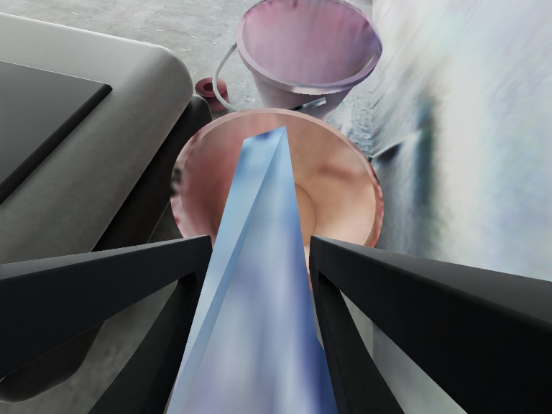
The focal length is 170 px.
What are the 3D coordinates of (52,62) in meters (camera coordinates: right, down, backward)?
(-0.301, -0.194, -0.232)

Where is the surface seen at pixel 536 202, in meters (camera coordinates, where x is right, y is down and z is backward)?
(0.221, -0.004, -0.146)

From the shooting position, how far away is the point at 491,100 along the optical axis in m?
0.201

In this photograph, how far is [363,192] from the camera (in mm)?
246

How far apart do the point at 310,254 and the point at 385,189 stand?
383 millimetres

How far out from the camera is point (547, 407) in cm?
1.0

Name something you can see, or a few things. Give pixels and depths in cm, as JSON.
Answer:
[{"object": "large pink bucket", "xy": [315, 77], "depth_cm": 46.6}]

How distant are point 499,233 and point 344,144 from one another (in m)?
0.188

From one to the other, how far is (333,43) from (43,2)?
1177 millimetres

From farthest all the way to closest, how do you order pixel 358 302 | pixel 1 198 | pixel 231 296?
pixel 1 198, pixel 231 296, pixel 358 302

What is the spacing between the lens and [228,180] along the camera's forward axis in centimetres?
30.9

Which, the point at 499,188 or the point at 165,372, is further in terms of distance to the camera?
the point at 499,188

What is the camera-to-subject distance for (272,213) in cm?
6.3

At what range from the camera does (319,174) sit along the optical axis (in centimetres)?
31.3

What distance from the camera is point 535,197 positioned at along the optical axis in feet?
0.485

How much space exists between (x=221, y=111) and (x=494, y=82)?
0.530m

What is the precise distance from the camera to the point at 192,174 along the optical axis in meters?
0.222

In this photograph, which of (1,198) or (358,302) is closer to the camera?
(358,302)
